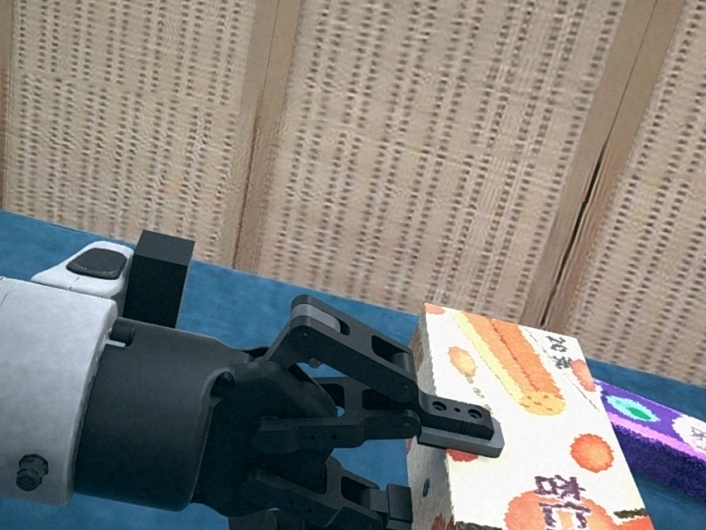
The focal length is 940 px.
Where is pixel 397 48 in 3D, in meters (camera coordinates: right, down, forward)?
(0.064, -0.308, 1.330)

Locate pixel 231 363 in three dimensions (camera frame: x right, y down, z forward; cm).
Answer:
(-5.0, 4.0, 38.0)

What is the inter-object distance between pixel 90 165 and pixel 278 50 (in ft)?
1.337

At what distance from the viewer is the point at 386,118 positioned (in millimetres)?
1376

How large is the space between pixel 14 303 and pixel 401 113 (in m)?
1.047

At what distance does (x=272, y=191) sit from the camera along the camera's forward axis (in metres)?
1.490

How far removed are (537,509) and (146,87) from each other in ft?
4.063

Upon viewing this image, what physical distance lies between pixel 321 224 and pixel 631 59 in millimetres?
529

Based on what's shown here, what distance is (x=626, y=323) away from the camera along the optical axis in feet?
4.431

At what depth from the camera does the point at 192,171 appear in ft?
4.989

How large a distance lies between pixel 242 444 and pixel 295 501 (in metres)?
0.035

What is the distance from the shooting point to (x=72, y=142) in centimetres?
156.6

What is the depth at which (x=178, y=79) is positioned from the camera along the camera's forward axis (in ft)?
4.796

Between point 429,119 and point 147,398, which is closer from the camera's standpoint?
point 147,398

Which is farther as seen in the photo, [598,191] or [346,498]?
[598,191]

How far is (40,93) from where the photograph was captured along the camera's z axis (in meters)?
1.547

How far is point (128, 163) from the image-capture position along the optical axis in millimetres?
1550

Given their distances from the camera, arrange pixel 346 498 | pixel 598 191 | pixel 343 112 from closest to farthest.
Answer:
pixel 346 498 < pixel 598 191 < pixel 343 112

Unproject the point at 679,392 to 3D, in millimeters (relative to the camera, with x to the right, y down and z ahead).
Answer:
(298, 116, 854)

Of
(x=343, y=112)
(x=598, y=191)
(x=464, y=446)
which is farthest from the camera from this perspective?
(x=343, y=112)

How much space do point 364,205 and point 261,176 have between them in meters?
0.175

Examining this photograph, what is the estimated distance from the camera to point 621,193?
4.240 feet

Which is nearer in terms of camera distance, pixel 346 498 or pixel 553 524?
pixel 553 524
